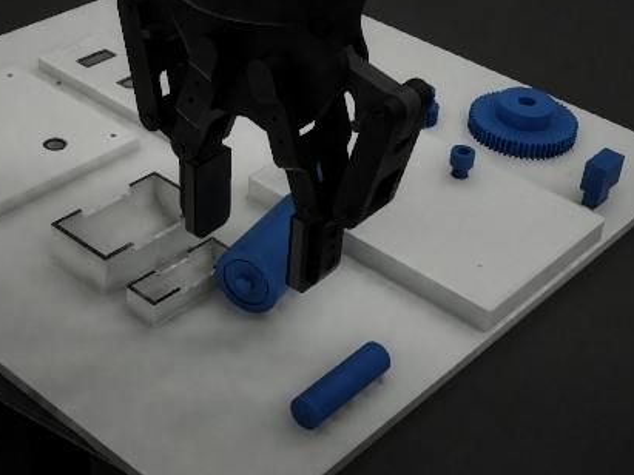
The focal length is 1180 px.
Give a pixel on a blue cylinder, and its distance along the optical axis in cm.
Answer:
(309, 414), 47.8 cm

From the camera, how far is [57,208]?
23.43 inches

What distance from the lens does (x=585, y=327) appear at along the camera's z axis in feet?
1.839

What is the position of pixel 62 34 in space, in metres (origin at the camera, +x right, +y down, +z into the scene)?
(-0.162, -0.129, 0.748)

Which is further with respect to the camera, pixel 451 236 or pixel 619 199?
pixel 619 199

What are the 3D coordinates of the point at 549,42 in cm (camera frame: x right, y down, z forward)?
(15.8, -13.3, 80.4)

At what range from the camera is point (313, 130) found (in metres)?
0.458

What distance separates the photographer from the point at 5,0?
797mm

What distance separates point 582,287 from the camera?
58.6 centimetres

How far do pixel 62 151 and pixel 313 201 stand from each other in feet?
0.723

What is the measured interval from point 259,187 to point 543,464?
0.206 m

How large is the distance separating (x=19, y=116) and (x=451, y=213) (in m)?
0.243

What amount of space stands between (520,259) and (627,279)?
0.213 feet

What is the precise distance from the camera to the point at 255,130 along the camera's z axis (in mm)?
671

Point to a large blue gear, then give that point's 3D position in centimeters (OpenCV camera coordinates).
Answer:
(529,121), at (12.0, -6.6, 66.8)

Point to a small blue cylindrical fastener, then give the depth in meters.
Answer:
(463, 154), 0.611 meters

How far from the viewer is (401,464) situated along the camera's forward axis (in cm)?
48.1

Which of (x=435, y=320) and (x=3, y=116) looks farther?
(x=3, y=116)

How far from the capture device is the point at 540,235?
1.914 feet

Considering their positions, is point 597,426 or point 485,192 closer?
point 597,426
